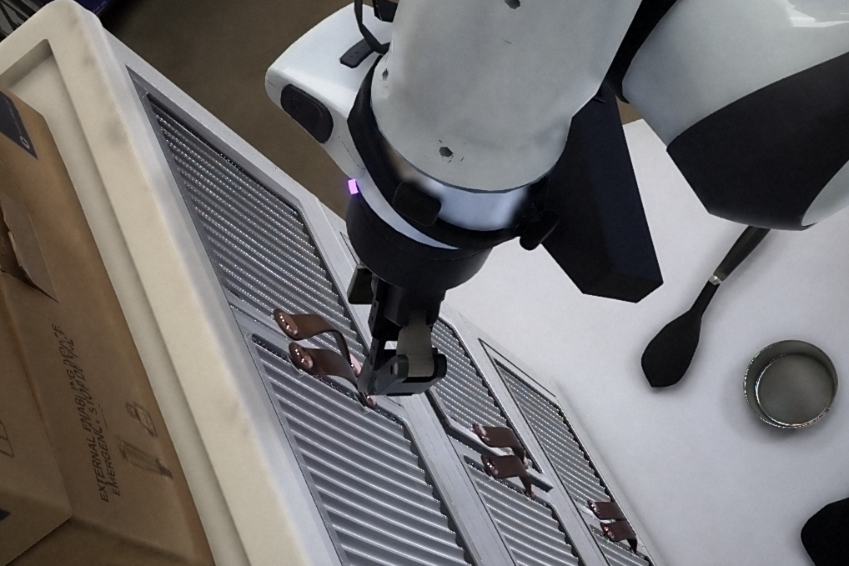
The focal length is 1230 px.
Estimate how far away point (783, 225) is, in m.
0.49
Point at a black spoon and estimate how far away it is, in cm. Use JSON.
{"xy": [666, 372], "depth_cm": 134.4}
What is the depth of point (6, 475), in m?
0.44
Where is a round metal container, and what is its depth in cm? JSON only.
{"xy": [792, 376], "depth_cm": 129.1}
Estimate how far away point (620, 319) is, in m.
1.41
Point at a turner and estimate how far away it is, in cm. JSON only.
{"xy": [840, 528], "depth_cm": 120.4}
